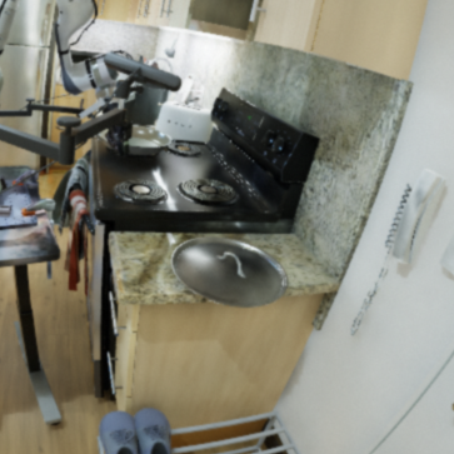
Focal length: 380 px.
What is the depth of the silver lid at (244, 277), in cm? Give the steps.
Physical span ~ 31.4 cm
Edges: (172, 253), (286, 291)
Span in pixels = sqrt((286 - 172)**2 + (291 - 253)**2) = 120 px
Depth = focal length * physical span / span in pixels = 380 * 31.4 / 120 = 99.4 cm
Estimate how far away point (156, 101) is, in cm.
209.3
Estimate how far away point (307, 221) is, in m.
1.223
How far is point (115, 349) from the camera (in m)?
1.282
